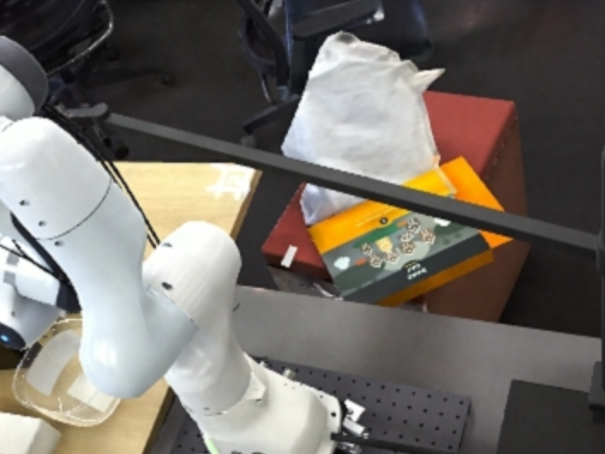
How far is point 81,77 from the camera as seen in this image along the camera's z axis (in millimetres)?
3182

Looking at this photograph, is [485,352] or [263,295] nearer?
[485,352]

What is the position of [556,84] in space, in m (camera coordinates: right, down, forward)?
(0.811, -0.455, 2.699)

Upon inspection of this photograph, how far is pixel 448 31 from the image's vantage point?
301.4 centimetres

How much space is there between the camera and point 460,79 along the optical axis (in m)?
2.838

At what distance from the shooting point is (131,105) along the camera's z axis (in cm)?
327.0

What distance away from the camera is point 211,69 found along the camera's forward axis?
10.731 ft

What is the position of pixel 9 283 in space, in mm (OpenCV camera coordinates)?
(-440, 85, 1206)

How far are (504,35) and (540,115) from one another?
429 mm

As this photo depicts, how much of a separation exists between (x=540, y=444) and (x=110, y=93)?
2637mm

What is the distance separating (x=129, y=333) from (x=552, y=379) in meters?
0.685

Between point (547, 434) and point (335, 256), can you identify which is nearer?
point (547, 434)

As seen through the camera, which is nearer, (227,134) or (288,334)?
(288,334)

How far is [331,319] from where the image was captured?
4.764ft

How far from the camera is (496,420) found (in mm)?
1259

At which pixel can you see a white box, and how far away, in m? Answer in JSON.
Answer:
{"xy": [4, 446], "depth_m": 1.379}

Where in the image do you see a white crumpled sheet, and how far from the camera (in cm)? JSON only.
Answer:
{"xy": [369, 103], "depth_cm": 176.7}

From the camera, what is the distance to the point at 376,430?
1.283 meters

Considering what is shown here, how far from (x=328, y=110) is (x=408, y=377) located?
2.185ft
